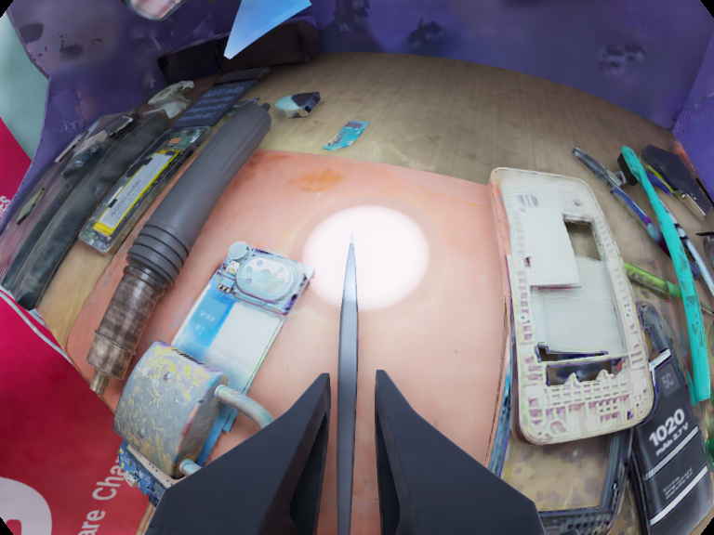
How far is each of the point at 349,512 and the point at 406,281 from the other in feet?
0.323

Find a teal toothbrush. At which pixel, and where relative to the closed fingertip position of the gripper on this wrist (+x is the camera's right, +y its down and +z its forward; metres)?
[631, 175], offset (0.194, -0.108, 0.035)

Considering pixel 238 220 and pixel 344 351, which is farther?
pixel 238 220

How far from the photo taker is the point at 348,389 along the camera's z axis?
106mm

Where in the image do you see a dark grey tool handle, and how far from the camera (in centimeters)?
[222,153], 16.6 centimeters

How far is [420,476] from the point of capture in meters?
0.042

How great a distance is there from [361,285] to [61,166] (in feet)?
1.323

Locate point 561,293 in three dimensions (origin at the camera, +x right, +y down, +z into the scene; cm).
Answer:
(8.8, 1.1, 10.9)

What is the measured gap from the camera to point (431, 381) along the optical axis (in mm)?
108

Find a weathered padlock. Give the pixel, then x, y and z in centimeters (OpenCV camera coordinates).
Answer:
[178,401], at (-6.7, 5.1, 9.1)

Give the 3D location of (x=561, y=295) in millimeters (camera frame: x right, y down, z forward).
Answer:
(88, 12, 108)

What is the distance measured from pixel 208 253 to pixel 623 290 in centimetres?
21.7

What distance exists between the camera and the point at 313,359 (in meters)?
0.118

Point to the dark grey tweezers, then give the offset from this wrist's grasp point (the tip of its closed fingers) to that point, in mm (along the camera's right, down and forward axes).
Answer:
(348, 453), offset (-2, 24, -12)

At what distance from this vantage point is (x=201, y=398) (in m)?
0.093

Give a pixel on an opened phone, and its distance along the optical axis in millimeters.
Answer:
(146,186), 197 millimeters

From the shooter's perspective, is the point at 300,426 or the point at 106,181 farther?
the point at 106,181

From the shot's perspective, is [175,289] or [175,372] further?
[175,289]

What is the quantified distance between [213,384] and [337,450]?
0.052m

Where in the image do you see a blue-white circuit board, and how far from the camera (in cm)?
(219,324), 12.7 cm

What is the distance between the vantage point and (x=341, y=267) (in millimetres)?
141

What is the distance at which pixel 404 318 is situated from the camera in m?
0.124

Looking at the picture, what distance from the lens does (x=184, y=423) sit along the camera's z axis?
0.284 ft
